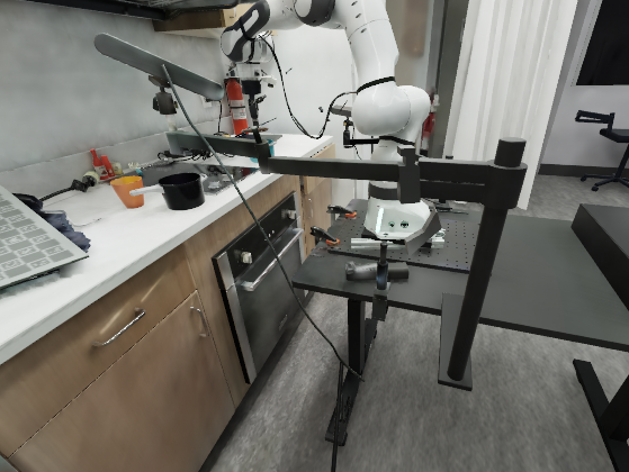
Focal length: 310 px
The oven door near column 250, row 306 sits 45.7 inches from the camera.
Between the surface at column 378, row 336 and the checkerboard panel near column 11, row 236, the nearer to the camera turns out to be the checkerboard panel near column 11, row 236.
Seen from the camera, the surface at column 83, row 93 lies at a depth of 47.3 inches.
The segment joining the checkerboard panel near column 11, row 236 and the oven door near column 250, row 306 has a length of 25.6 inches.
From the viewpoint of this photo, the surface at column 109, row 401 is 28.0 inches away.
